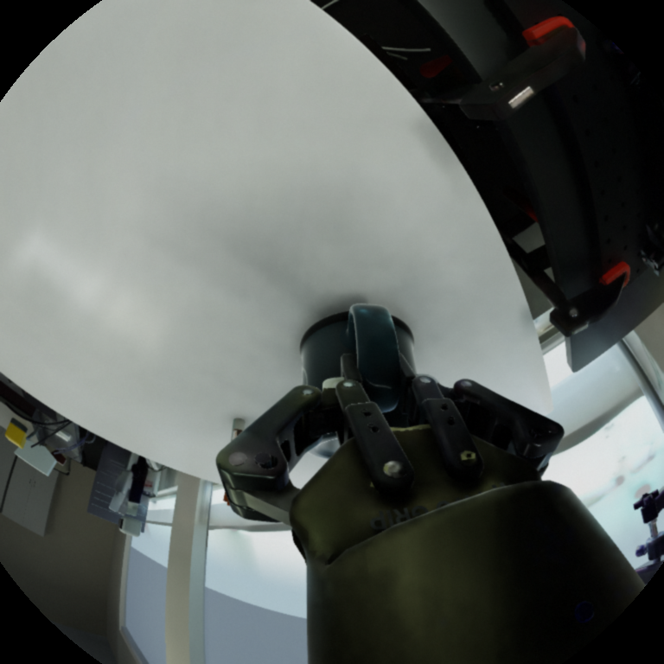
> Could you estimate how far the point at (167, 103) is from the camera in meters? Leave out the unit.
0.106
> Checking: how far is the point at (52, 398) from my camera right now in meters? Leave out the unit.
0.338
> Verify: the point at (328, 94) has smaller depth from the camera than the point at (609, 322).
Yep.
> In this picture, how far from the camera is the point at (314, 443) in meters? Leave out the unit.
0.119
> Tell me the distance from the camera to the point at (390, 482). (Unit: meters) Leave out the unit.
0.067
> Determine whether the point at (383, 412) is positioned at a distance of less than 0.091m from the camera.
Nope.
